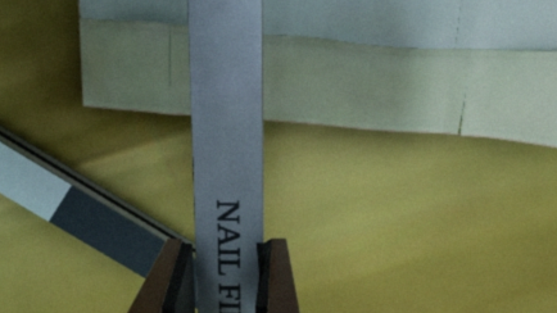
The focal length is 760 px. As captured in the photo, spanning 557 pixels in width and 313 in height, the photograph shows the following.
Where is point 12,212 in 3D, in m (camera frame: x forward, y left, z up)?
(0.312, 0.109, -0.023)

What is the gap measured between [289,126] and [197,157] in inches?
3.63

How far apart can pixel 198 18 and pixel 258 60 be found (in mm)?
19

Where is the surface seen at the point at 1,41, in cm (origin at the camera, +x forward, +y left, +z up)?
(28.6, 10.4, 4.3)

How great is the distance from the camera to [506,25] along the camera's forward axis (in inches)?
10.57

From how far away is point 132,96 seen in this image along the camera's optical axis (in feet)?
0.934

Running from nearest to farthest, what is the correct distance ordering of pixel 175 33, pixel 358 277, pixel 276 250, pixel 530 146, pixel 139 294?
1. pixel 139 294
2. pixel 276 250
3. pixel 175 33
4. pixel 530 146
5. pixel 358 277

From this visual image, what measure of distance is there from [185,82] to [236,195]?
8.4cm

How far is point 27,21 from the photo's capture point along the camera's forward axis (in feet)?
0.929

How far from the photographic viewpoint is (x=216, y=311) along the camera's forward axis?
221mm

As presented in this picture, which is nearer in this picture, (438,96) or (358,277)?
(438,96)

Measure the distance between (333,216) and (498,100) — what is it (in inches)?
3.16

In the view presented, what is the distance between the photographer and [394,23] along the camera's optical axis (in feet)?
0.897

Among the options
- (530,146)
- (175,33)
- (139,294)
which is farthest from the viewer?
(530,146)

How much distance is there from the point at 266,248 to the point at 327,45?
9.7 cm

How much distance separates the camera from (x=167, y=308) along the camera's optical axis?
0.588ft

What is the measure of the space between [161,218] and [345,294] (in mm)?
84

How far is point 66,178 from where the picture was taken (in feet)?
0.962

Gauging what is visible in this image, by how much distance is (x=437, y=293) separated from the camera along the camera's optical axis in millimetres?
318

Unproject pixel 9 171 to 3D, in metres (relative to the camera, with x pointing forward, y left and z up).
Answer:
(0.291, 0.103, -0.006)

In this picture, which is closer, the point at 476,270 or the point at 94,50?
the point at 94,50

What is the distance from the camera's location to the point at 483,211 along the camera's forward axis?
30.4 centimetres

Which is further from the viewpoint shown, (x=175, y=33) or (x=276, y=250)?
(x=175, y=33)
